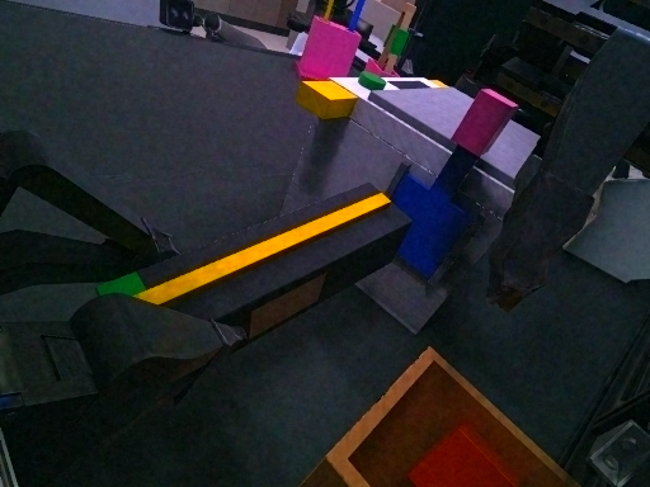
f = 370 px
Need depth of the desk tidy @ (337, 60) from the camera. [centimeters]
around 67.5cm

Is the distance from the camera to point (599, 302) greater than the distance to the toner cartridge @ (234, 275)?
yes

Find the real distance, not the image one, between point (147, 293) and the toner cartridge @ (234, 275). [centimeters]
around 3.2cm

